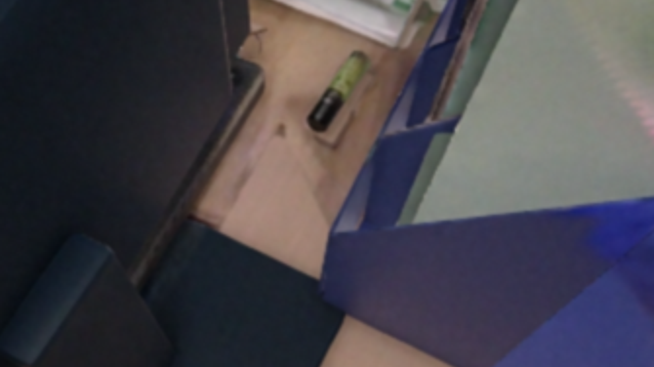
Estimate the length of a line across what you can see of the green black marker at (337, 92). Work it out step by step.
Real span ≈ 6.1 cm
Endpoints: (312, 129), (352, 72)
Span in the image = sqrt((352 - 312)^2 + (129 - 72)^2) = 70 px
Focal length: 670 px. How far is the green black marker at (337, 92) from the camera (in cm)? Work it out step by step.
Distance = focal length * real span / span in the image = 670 * 6.1 / 70 = 58.4 cm
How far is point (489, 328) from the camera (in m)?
0.407
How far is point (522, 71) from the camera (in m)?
0.325
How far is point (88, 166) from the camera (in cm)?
31.7
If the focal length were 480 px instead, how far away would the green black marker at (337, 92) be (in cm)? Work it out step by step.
Distance = focal length * real span / span in the image = 480 * 6.1 / 70 = 41.8 cm
